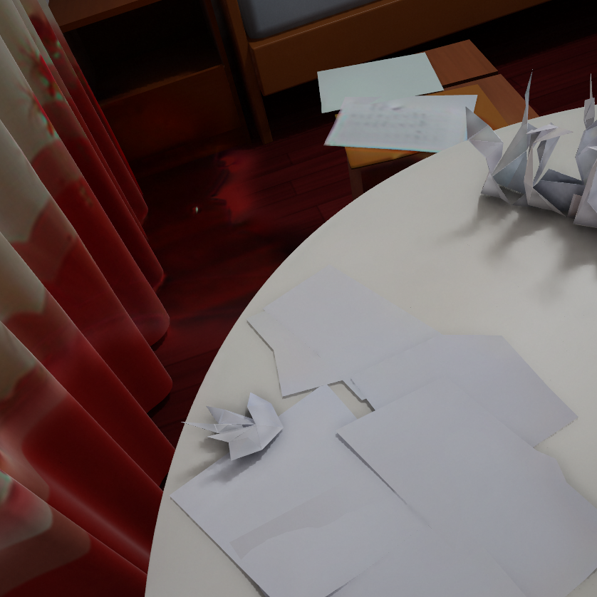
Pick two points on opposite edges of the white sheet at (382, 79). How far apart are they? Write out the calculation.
Physical span ≈ 26.9 cm
Endpoints: (319, 92), (434, 70)
Span in pixels = √((434 − 319)² + (92 − 70)²) = 117 px
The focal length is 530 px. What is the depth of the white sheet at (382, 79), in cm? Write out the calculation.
Distance from the camera = focal length × physical span / span in pixels = 530 × 26.9 / 117 = 121.9 cm
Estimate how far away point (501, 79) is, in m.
1.144
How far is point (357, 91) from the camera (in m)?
1.234
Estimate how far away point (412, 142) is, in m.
1.053
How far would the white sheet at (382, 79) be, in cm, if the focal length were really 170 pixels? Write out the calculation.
Distance from the camera = focal length × physical span / span in pixels = 170 × 26.9 / 117 = 39.1 cm
